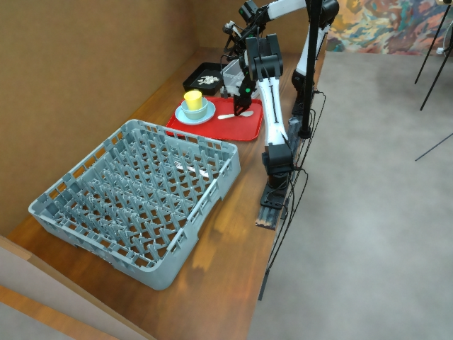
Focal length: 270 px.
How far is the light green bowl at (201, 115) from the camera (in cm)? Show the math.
Physical span ≈ 10.0 cm
Opposite edges: (185, 115), (207, 110)
Span in the image = √((207 - 185)² + (115 - 110)²) = 23 px
Distance from the camera = focal length · physical span / span in the image = 270 · 10.0 / 23 = 117.4 cm
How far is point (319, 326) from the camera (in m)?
1.287
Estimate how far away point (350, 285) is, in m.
1.401
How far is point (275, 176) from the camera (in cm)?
83.4
